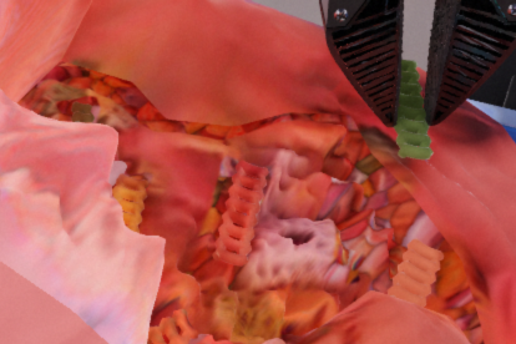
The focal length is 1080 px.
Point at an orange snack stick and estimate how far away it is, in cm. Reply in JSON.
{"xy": [415, 276], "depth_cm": 41.3}
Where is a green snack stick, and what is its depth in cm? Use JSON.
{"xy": [408, 140], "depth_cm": 40.0}
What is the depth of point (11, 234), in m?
0.290
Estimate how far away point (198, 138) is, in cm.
45.7
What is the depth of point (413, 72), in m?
0.420
